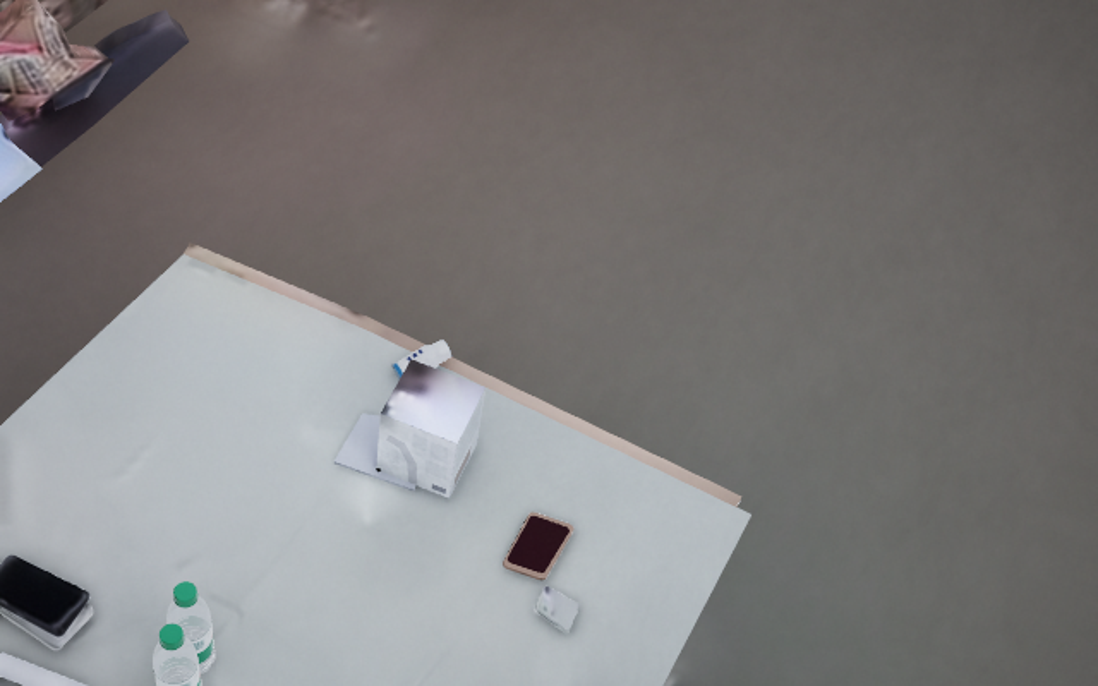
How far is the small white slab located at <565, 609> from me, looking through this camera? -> 2.45 meters
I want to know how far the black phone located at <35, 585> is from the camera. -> 2.34 meters
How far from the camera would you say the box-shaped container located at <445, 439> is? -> 2.44 meters
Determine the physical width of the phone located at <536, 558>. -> 0.08 meters
